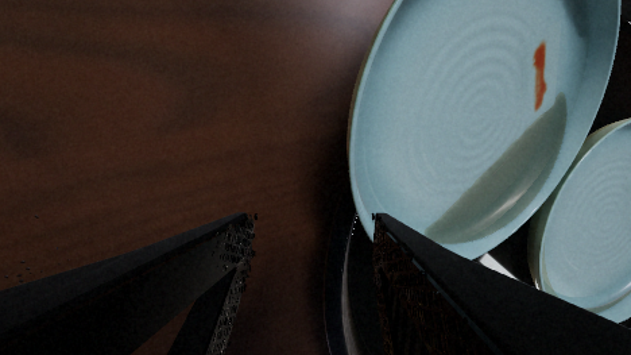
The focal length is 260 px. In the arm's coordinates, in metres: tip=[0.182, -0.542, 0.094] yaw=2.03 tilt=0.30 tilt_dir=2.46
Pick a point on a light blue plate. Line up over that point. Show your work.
Light blue plate: pixel (630, 185)
Where the gripper would land: (292, 171)
Gap right in the image ≈ 0.282 m
Gap up in the image ≈ -0.032 m
Image right, in the arm's axes = (cos(yaw), sin(yaw)) = (cos(2.03), sin(2.03)) = (-0.443, 0.896)
Image up, in the arm's axes = (-sin(yaw), cos(yaw)) = (-0.896, -0.443)
Move = gap right * image right + gap up * image up = 0.282 * (-0.443, 0.896) + (-0.032) * (-0.896, -0.443) = (-0.096, 0.267) m
New position = tip + move = (0.182, -0.542) + (-0.096, 0.267) = (0.086, -0.275) m
Length of the move = sqrt((-0.096)^2 + 0.267^2) = 0.284 m
Lined up before moving (within 0.02 m)? 0.284 >= 0.02, so no
